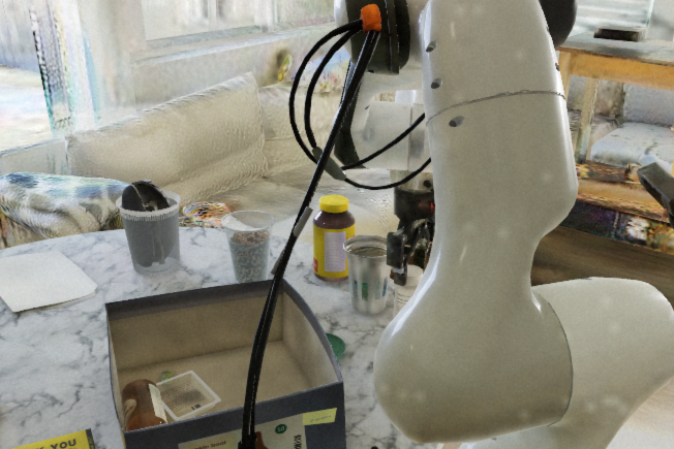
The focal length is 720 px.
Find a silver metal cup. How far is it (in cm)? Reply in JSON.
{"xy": [363, 259], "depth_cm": 122.7}
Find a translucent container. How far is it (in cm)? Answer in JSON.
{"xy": [156, 248], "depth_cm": 135.2}
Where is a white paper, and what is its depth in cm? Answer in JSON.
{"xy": [51, 282], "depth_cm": 132.3}
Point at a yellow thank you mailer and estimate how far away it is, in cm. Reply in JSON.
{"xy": [49, 448], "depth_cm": 94.3}
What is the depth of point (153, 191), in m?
1.39
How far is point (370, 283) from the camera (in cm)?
125.7
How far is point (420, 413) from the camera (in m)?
0.49
